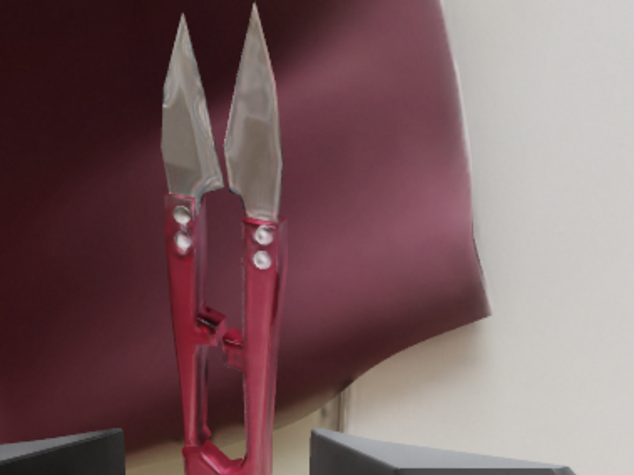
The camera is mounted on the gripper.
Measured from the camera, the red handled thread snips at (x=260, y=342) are 15.8 cm away.
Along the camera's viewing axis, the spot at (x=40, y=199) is 15.8 cm out.
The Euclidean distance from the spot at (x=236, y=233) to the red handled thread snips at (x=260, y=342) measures 2.2 cm.
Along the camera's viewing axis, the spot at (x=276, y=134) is 14.6 cm out.
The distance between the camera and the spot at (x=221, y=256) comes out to 16.4 cm.
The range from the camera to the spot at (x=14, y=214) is 16.0 cm.
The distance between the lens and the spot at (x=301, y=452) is 18.4 cm.
